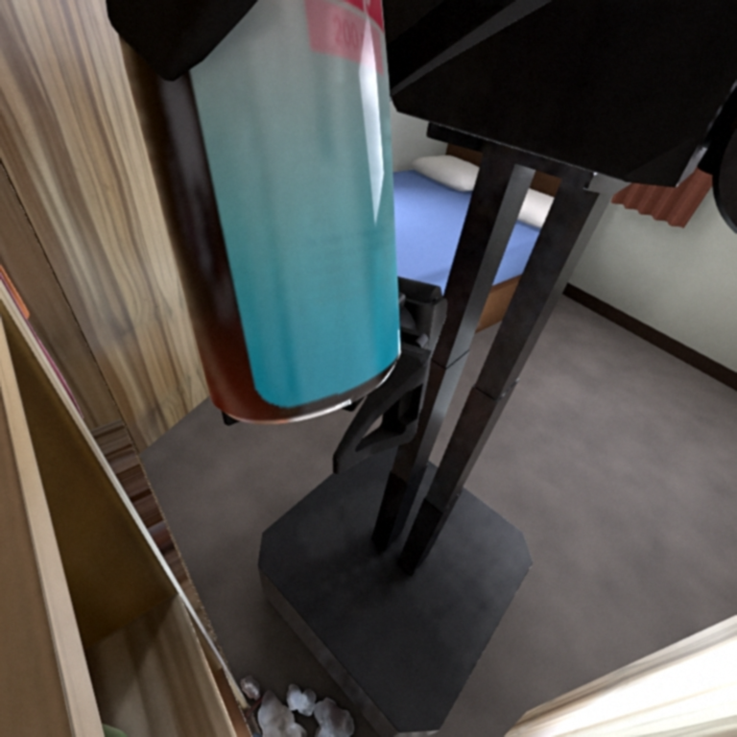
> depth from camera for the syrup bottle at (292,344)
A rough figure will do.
0.09 m.
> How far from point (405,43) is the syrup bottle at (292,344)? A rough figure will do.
0.09 m.
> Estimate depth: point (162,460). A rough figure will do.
1.51 m.
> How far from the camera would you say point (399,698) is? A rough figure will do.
0.87 m.
